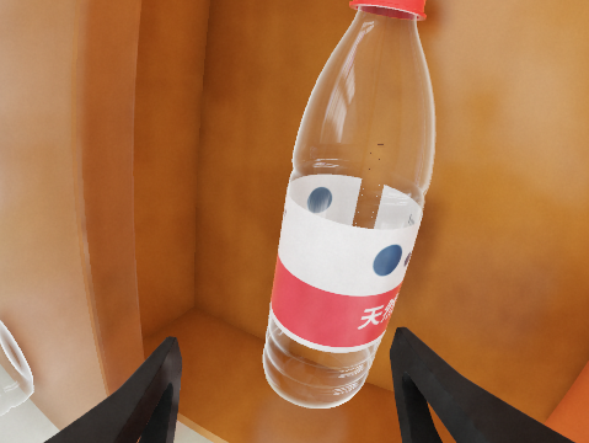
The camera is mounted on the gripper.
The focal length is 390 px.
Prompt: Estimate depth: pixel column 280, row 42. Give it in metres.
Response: 0.198 m, roughly.

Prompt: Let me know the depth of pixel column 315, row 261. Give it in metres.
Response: That's 0.160 m.

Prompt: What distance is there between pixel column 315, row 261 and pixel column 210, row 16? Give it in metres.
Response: 0.162 m or so.

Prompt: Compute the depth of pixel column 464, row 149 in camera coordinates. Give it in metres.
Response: 0.176 m.

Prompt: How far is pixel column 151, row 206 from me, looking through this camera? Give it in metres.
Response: Depth: 0.225 m.

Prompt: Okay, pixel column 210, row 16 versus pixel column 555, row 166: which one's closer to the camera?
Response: The nearer one is pixel column 555, row 166.

